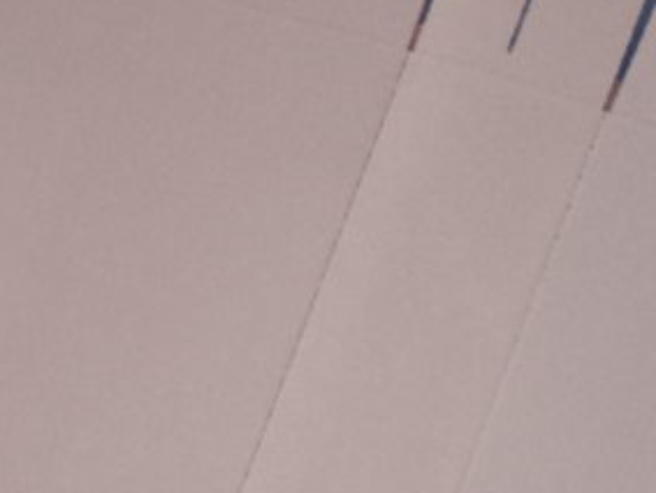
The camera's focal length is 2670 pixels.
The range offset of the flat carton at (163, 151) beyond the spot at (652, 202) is 17cm.
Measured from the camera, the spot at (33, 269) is 124cm away.
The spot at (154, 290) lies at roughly 116cm from the camera.
